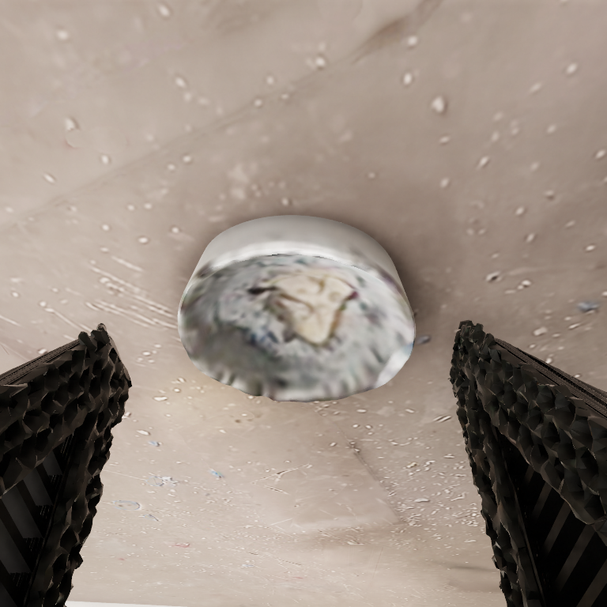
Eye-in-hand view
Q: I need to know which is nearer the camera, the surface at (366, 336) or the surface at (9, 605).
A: the surface at (9, 605)
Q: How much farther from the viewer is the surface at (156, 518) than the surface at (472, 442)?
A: 12.1 cm
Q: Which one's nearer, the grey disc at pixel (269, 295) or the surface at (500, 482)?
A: the surface at (500, 482)
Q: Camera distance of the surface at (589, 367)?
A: 13.1 cm
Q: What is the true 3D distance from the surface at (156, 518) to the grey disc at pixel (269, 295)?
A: 15.5 cm
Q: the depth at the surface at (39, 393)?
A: 7.2 cm
